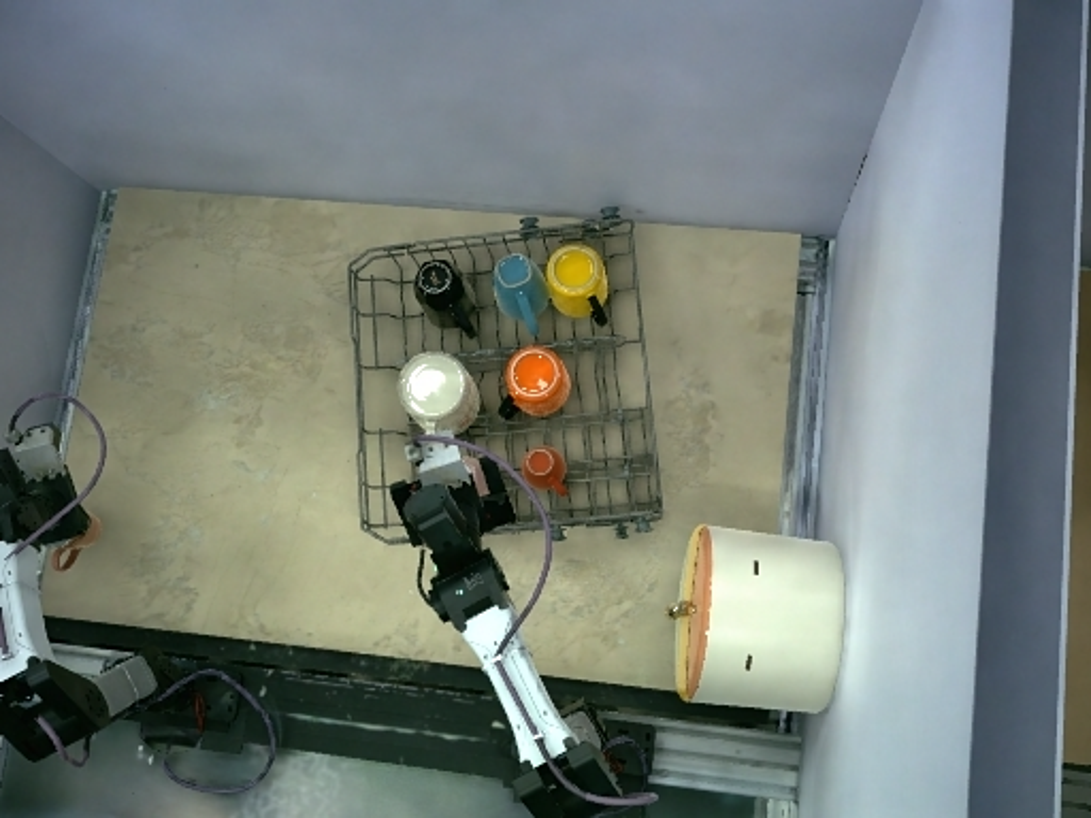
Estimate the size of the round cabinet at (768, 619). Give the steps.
Physical size ~ 23.8 cm
Edges: (665, 610), (843, 626)
Size in pixels = sqrt((843 - 665)**2 + (626 - 610)**2) = 179 px
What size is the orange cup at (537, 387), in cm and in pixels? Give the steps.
Physical size ~ 9.7 cm
Edges: (507, 380), (568, 395)
Size in pixels = sqrt((568 - 507)**2 + (395 - 380)**2) = 63 px
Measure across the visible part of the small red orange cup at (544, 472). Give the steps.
Physical size ~ 6.6 cm
Edges: (544, 445), (544, 489)
Size in pixels = 489 - 445 = 44 px
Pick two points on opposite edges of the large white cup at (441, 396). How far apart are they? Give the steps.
Physical size ~ 13.7 cm
Edges: (409, 360), (468, 426)
Size in pixels = sqrt((468 - 409)**2 + (426 - 360)**2) = 89 px
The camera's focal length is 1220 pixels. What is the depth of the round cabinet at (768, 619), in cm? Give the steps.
Distance from the camera = focal length * physical size / size in pixels = 1220 * 23.8 / 179 = 162.2 cm
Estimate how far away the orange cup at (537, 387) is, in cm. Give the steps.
Distance from the camera = focal length * physical size / size in pixels = 1220 * 9.7 / 63 = 187.8 cm
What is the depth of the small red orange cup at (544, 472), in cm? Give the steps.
Distance from the camera = focal length * physical size / size in pixels = 1220 * 6.6 / 44 = 183.0 cm
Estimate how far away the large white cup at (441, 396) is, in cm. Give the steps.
Distance from the camera = focal length * physical size / size in pixels = 1220 * 13.7 / 89 = 187.8 cm
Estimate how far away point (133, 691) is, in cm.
161.4
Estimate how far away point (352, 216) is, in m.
1.954
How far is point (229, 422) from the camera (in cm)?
190.3
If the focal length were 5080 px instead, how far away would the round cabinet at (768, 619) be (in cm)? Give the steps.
Distance from the camera = focal length * physical size / size in pixels = 5080 * 23.8 / 179 = 675.4 cm
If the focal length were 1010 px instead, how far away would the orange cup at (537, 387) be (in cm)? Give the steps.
Distance from the camera = focal length * physical size / size in pixels = 1010 * 9.7 / 63 = 155.5 cm
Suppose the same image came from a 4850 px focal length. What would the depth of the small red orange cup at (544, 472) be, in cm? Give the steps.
Distance from the camera = focal length * physical size / size in pixels = 4850 * 6.6 / 44 = 727.5 cm
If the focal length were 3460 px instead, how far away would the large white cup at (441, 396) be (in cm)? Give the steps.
Distance from the camera = focal length * physical size / size in pixels = 3460 * 13.7 / 89 = 532.6 cm
